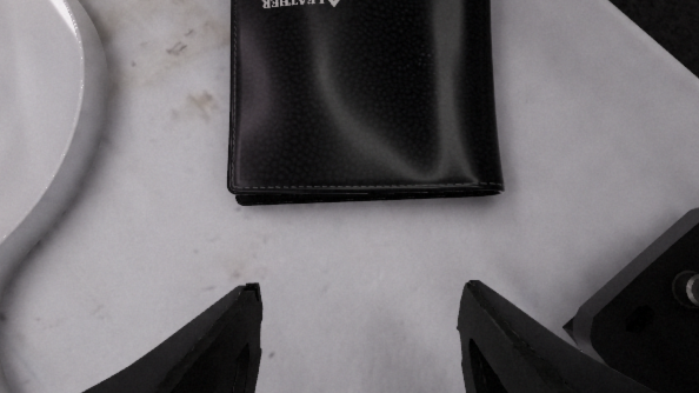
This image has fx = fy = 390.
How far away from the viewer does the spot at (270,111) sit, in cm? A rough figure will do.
~16 cm
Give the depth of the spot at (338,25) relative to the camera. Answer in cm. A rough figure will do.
~16 cm
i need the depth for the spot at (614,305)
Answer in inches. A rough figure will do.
~5 in
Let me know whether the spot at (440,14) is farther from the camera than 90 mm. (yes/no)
yes
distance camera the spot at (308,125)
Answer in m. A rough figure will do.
~0.16 m
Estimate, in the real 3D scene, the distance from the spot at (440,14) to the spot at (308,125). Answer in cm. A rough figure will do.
~7 cm
